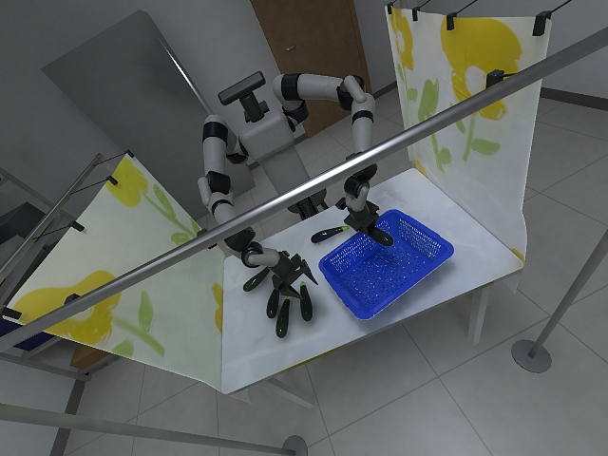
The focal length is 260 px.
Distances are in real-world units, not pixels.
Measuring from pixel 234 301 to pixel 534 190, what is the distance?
78.76 inches

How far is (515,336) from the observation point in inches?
48.68

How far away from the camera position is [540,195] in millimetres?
1657

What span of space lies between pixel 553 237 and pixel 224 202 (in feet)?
5.92

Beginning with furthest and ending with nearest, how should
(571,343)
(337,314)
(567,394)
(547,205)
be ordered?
1. (547,205)
2. (571,343)
3. (567,394)
4. (337,314)

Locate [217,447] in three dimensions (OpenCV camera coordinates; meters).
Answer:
(-0.484, 1.224, 1.424)

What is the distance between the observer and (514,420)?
1060mm

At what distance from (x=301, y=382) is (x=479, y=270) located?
1163 mm

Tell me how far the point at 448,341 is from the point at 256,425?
44.72 inches

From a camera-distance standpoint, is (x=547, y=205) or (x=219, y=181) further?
(x=547, y=205)

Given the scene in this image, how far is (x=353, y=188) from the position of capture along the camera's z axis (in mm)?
712

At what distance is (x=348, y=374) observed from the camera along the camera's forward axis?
140.9 cm

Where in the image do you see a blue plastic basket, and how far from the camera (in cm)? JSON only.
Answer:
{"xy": [333, 275], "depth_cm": 94.2}

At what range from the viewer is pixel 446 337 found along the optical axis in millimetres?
1345

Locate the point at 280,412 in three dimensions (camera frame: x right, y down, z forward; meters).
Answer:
(-0.129, 1.022, 1.416)

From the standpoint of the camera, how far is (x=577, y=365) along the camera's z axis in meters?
1.09

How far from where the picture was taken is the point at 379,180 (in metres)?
2.36

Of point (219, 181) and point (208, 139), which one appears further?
point (208, 139)

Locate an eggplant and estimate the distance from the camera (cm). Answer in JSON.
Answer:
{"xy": [281, 324], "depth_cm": 89.1}
